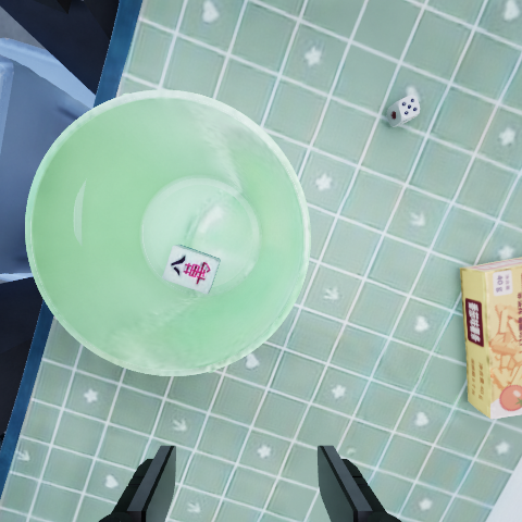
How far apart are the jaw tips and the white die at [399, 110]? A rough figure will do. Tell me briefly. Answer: Around 0.28 m, I'd say.
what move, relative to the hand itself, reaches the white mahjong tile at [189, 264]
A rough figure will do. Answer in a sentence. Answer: Go 0.05 m to the left, 0.11 m up and 0.09 m forward.
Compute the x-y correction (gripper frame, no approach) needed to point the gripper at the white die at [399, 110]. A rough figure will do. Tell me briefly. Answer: It's 0.13 m to the right and 0.24 m up.
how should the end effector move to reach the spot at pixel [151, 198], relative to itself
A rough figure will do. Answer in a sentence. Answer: The spot at pixel [151, 198] is 0.09 m to the left, 0.17 m up and 0.09 m forward.
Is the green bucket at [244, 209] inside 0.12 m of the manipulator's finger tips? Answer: No.
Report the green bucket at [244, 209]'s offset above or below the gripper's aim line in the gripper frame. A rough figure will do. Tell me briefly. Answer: Move the gripper 0.16 m up.
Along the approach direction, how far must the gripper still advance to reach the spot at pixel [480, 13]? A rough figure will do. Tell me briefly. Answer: Around 0.06 m forward.
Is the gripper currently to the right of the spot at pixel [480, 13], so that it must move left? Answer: No.
